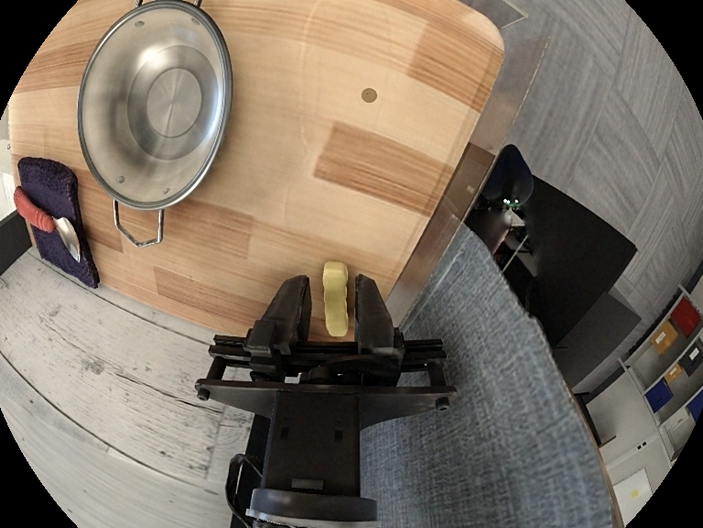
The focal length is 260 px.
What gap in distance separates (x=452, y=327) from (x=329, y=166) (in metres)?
0.100

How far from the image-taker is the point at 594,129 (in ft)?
1.814

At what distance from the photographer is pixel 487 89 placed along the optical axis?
0.094 metres

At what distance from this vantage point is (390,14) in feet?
0.249

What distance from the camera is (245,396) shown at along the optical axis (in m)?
0.082

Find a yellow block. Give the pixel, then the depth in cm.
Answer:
[334, 316], 16.0 cm

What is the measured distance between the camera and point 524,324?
8.0 centimetres

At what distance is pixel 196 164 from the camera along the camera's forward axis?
102mm

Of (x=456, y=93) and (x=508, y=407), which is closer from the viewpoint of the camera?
(x=508, y=407)

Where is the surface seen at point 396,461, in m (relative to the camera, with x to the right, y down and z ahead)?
(0.027, 0.116, 0.122)

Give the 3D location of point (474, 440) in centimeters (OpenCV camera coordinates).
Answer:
(4.9, 7.0, 8.0)

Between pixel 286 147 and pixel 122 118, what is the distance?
99 mm

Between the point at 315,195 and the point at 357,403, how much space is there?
96 mm

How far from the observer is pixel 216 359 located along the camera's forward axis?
0.310ft

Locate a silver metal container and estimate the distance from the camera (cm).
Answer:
[139,102], 8.8 cm

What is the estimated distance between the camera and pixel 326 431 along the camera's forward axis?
66 millimetres

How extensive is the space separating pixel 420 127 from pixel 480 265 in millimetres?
71

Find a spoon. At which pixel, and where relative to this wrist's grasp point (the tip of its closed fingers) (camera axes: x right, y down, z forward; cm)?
[59, 225], offset (-22.3, -4.5, -2.5)

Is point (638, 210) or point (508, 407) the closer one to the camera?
point (508, 407)

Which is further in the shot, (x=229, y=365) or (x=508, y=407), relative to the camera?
(x=229, y=365)
